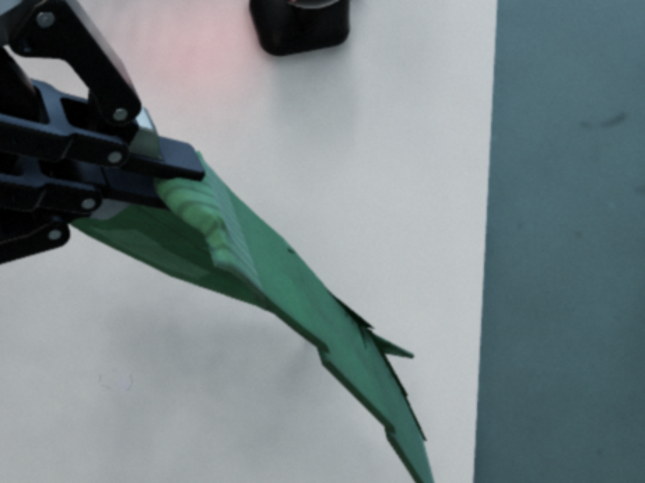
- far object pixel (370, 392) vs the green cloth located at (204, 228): pixel (370, 392)
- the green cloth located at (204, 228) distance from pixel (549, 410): 53 in
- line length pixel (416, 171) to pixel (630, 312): 38 in
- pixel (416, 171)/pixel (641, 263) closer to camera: pixel (416, 171)
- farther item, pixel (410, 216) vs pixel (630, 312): pixel (630, 312)
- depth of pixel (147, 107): 33 in
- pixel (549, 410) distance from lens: 61 in
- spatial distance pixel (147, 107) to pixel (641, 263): 46 in
